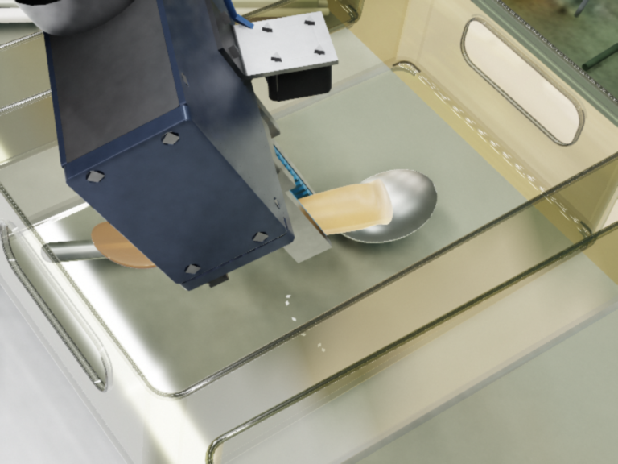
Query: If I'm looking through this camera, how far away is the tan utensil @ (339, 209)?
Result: 505 millimetres
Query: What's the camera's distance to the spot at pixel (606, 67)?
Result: 1637 millimetres
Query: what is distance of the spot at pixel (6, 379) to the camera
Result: 489 millimetres
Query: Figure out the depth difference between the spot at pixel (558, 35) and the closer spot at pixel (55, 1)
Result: 1310 millimetres
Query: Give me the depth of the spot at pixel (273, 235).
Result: 385 millimetres
